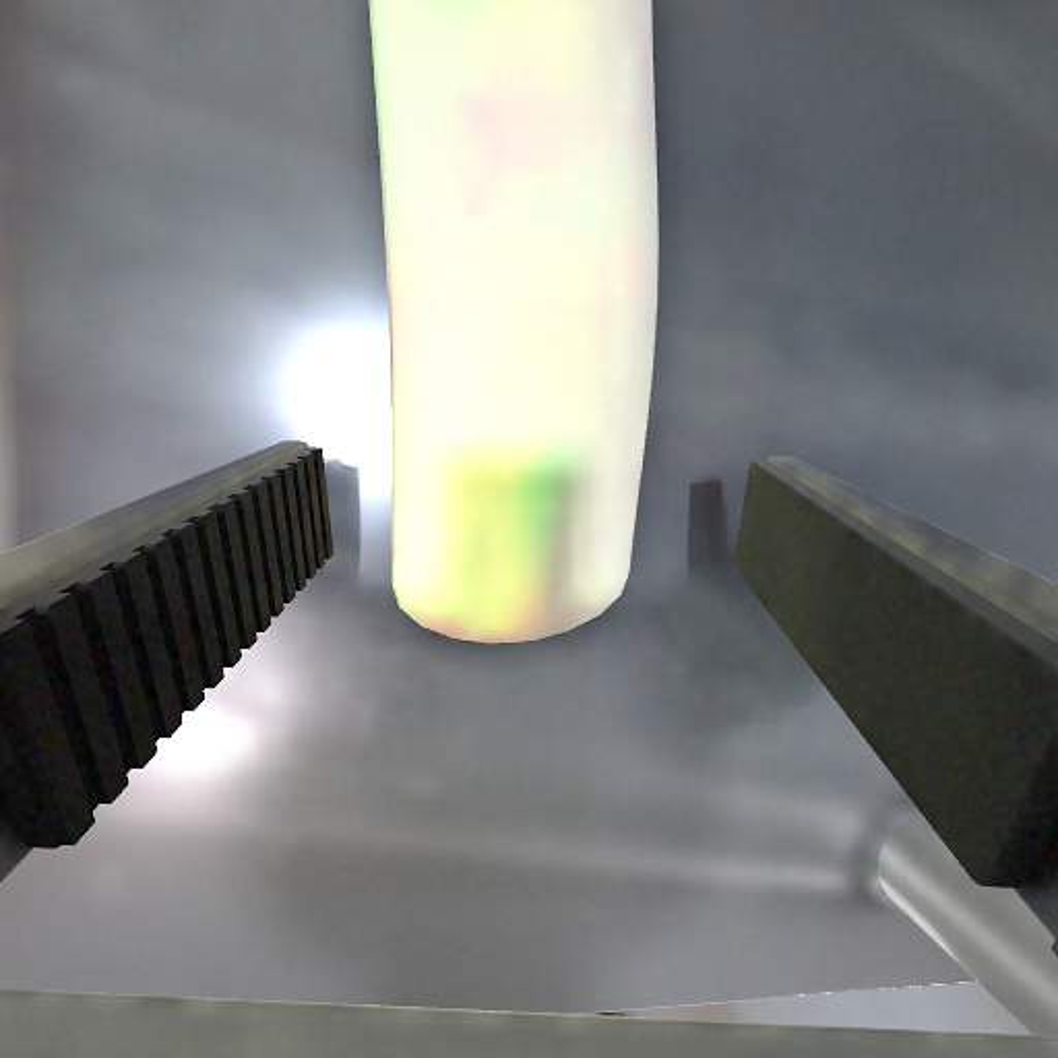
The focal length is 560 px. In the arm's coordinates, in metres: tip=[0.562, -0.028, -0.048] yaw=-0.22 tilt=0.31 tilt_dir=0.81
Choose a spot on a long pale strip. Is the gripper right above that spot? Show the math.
Long pale strip: pixel (534, 166)
Spot straight below the gripper: (529, 487)
Error right in the picture ≈ -0.001 m
Error up in the picture ≈ 0.065 m
Picture right, in the arm's axes = (cos(yaw), sin(yaw)) = (cos(-0.22), sin(-0.22)) = (0.976, -0.218)
Picture up, in the arm's axes = (-sin(yaw), cos(yaw)) = (0.218, 0.976)
Move = error right * picture right + error up * picture up = -0.001 * (0.976, -0.218) + 0.065 * (0.218, 0.976) = (0.013, 0.064) m
Goal = tip + move = (0.562, -0.028) + (0.013, 0.064) = (0.575, 0.036) m
Distance to move = sqrt(0.013^2 + 0.064^2) = 0.065 m
Lined up (within 0.02 m)? 0.065 >= 0.02, so no
